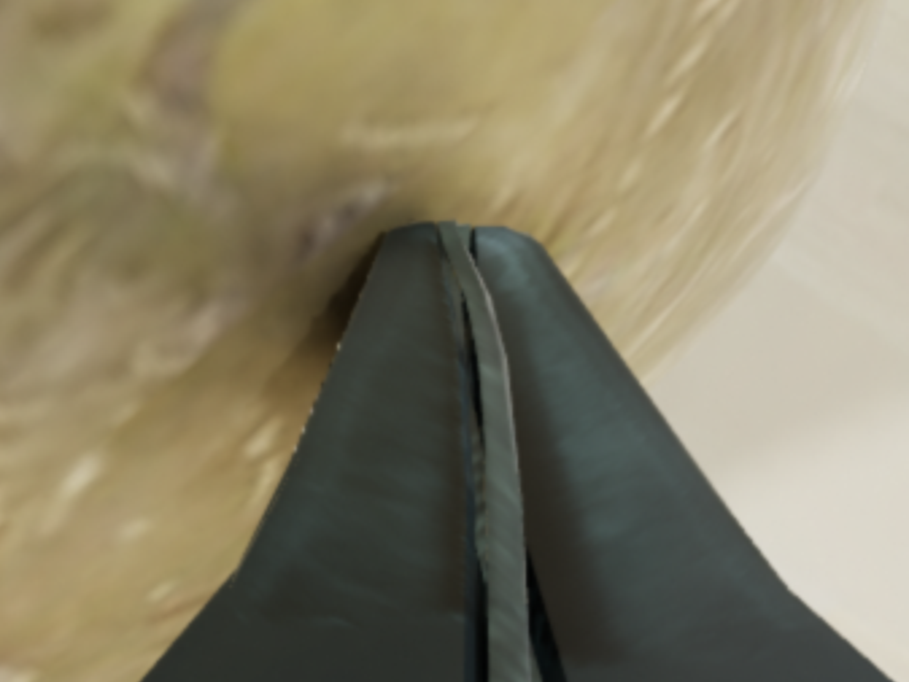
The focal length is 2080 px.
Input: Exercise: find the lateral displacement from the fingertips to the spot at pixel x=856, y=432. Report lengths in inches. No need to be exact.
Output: 3 in right
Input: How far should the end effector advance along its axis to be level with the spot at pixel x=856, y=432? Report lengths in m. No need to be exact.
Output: 0.14 m
